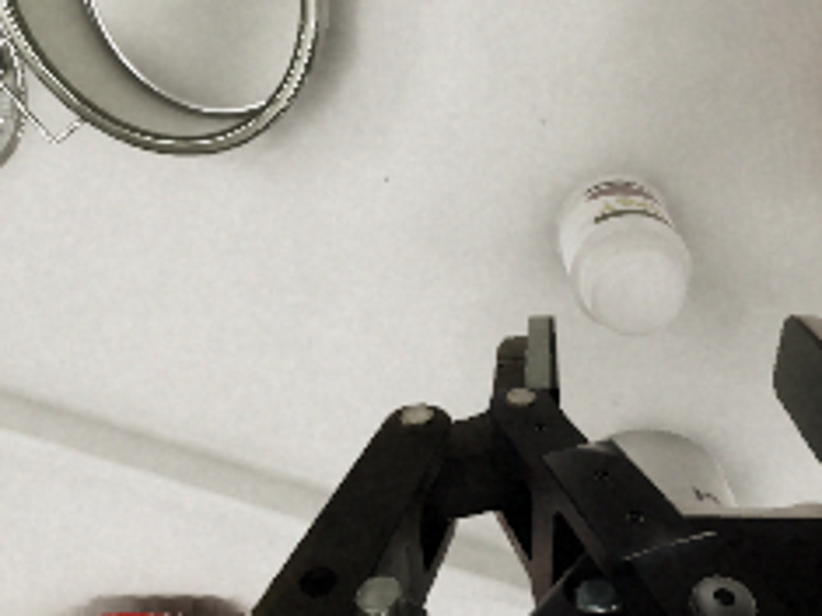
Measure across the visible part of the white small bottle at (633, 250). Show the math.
Actual size ≈ 3.6 cm
Edges: (570, 279), (674, 232)
Apparent size = √((674 - 570)² + (279 - 232)²) = 114 px
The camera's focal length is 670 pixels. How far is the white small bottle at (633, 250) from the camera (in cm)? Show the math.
Depth = focal length × actual size / apparent size = 670 × 3.6 / 114 = 21.2 cm
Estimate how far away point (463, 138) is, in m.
0.25
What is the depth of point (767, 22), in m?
0.23
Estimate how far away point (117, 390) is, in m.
0.31
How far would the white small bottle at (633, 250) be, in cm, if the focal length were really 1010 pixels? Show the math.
Depth = focal length × actual size / apparent size = 1010 × 3.6 / 114 = 31.9 cm
